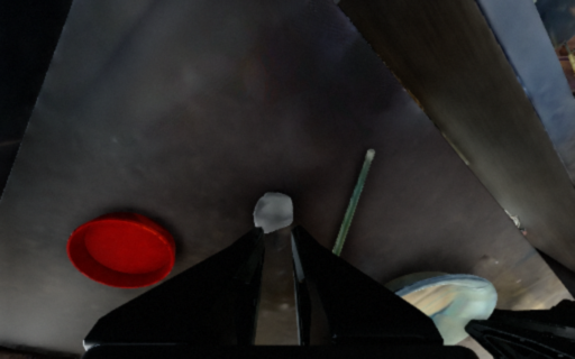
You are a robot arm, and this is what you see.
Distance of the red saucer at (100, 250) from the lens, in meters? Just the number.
0.121

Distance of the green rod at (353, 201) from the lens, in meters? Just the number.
0.128

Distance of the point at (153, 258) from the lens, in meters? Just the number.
0.128

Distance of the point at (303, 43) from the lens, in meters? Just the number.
0.090

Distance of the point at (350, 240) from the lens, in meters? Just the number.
0.148

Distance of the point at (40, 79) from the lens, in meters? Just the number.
0.083

